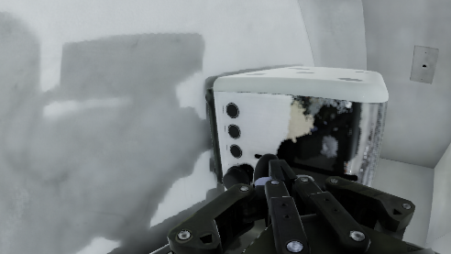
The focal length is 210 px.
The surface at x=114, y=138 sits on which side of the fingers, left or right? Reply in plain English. With respect to the fingers, the surface at x=114, y=138 is located on the left.
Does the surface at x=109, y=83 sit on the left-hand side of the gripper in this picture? Yes.
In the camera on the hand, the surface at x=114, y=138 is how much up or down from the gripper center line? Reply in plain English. The TCP, moving up or down in the tool frame to center on the surface at x=114, y=138, needs to go 1.0 inches up.
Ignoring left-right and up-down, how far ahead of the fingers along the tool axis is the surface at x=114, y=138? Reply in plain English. The remaining forward travel before the fingers are even with the surface at x=114, y=138 is 0.2 inches.
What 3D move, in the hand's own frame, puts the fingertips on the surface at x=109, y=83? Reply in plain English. The hand-frame displacement from the fingertips to the surface at x=109, y=83 is 5.4 inches left, 2.9 inches up and 0.3 inches forward.
